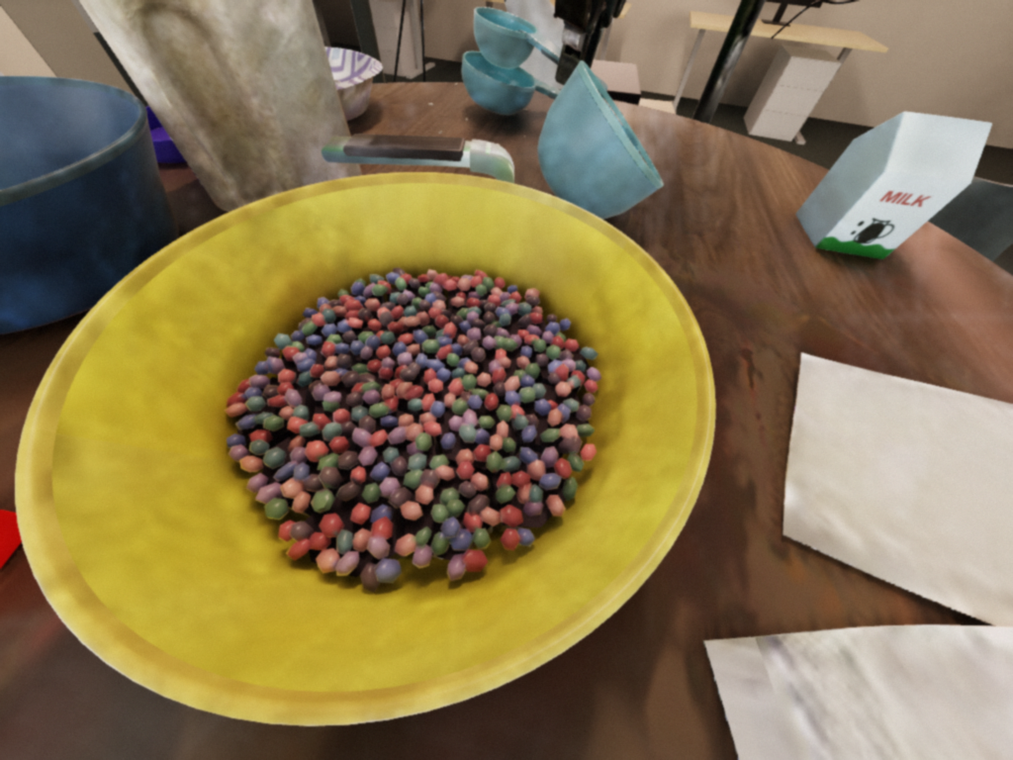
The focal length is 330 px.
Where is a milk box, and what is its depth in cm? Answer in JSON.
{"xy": [912, 187], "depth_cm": 21.1}
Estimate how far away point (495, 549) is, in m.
0.110
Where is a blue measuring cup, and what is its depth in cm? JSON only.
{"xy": [505, 38], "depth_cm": 30.0}
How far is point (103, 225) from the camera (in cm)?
15.8
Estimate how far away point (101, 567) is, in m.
0.063
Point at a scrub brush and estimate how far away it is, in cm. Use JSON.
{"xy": [497, 164], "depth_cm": 17.5}
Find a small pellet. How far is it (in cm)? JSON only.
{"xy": [518, 497], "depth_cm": 10.4}
